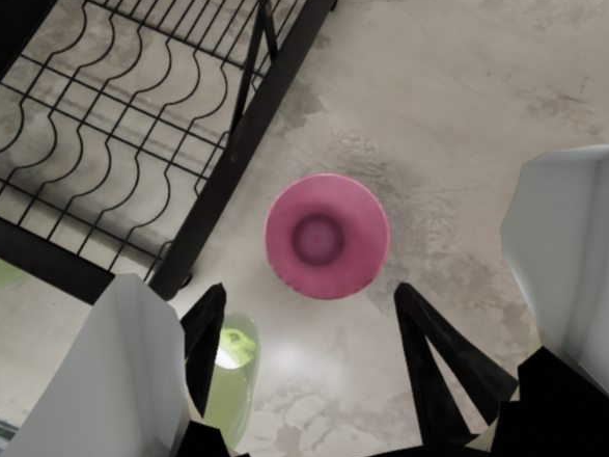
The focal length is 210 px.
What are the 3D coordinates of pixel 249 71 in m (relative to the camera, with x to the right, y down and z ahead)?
(-0.043, -0.121, 0.161)

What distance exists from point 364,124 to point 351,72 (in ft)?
0.220

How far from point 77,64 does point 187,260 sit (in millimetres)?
289

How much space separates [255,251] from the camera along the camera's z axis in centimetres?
23.4

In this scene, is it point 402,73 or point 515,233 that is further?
point 402,73

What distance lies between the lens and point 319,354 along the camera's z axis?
225 millimetres

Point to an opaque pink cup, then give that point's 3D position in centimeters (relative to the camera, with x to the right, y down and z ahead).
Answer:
(333, 230), at (3.1, 0.2, 23.2)

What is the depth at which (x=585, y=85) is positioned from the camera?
0.250m

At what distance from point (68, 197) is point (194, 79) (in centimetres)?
19.8

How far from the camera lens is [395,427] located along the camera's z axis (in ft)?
0.719

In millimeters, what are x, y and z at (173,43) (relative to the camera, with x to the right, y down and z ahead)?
(-160, -226, 255)

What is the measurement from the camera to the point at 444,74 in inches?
9.90

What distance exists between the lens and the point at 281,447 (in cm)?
21.7

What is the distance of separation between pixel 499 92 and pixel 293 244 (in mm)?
302

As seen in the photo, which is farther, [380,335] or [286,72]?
[380,335]

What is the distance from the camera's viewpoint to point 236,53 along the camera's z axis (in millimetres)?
254

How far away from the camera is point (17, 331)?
22.7cm

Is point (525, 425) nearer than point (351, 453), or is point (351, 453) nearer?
point (525, 425)
